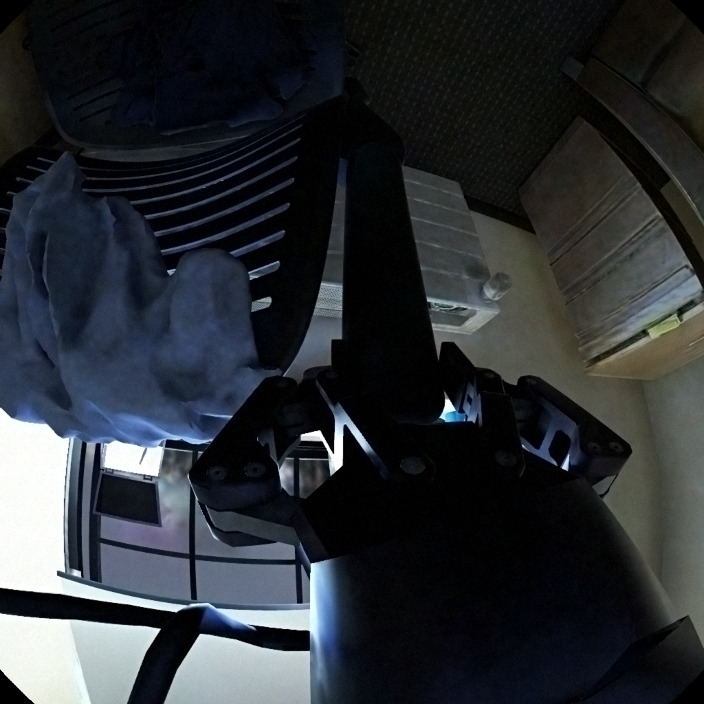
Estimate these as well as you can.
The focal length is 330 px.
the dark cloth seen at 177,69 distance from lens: 24.2 cm
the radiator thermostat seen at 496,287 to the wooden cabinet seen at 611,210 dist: 44.8 cm
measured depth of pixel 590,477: 8.2 cm
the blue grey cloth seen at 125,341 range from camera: 21.2 cm
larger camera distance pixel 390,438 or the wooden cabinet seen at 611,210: the wooden cabinet seen at 611,210
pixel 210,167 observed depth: 30.5 cm
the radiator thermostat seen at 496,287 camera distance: 60.3 cm
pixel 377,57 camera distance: 59.8 cm
